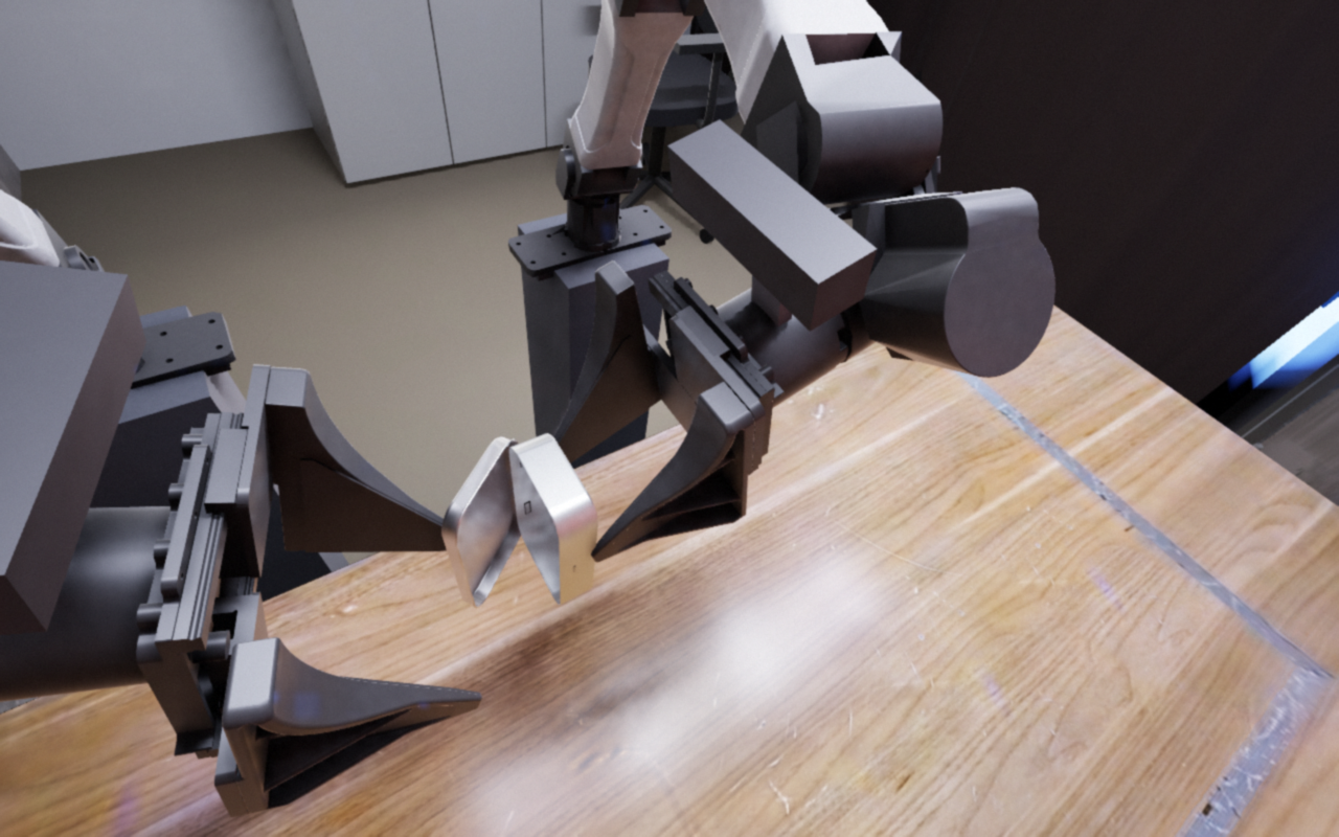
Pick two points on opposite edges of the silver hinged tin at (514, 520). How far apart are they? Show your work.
Actual span ≈ 6.7 cm
Endpoints: (442, 523), (597, 517)
Apparent span = sqrt((597 - 442)^2 + (523 - 517)^2) = 155 px
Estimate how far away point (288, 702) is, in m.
0.167
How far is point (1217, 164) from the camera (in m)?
1.485
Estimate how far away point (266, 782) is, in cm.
20.2
